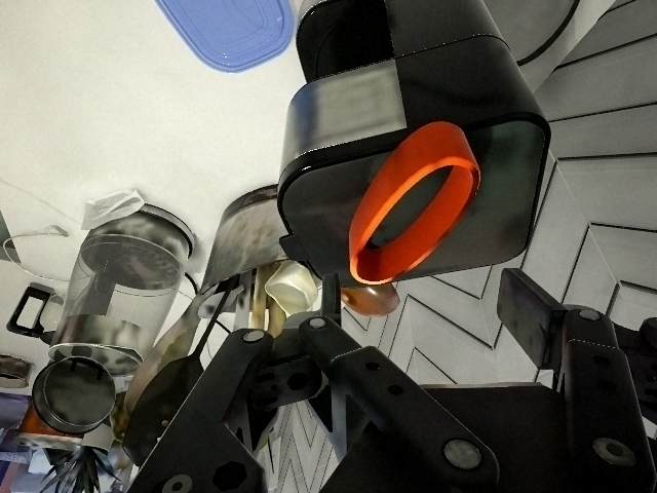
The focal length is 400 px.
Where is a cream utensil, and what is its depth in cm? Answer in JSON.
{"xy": [287, 295], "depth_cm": 51.8}
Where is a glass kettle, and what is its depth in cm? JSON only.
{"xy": [101, 310], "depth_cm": 52.2}
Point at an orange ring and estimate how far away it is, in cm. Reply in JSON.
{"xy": [410, 155], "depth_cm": 20.1}
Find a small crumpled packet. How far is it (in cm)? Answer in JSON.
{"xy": [104, 213], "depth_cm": 61.1}
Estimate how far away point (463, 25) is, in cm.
26.3
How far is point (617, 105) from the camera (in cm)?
35.8
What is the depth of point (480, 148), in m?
0.21
